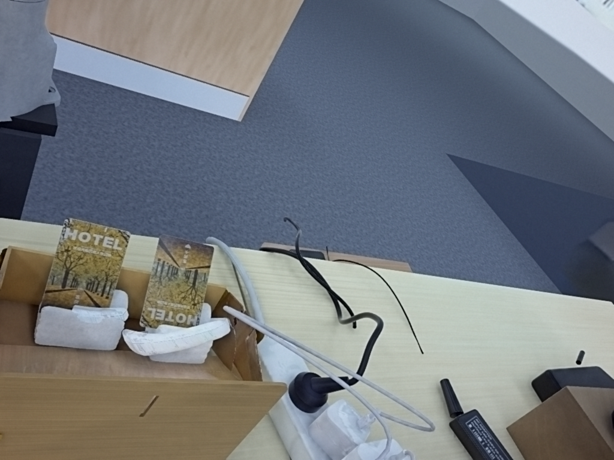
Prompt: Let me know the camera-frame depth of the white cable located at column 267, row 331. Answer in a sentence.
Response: In this image, the depth of the white cable located at column 267, row 331 is roughly 39.2 cm.

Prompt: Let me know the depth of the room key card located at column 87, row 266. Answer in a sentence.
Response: In this image, the depth of the room key card located at column 87, row 266 is roughly 44.4 cm.

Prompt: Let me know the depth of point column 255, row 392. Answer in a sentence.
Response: In this image, the depth of point column 255, row 392 is roughly 35.9 cm.

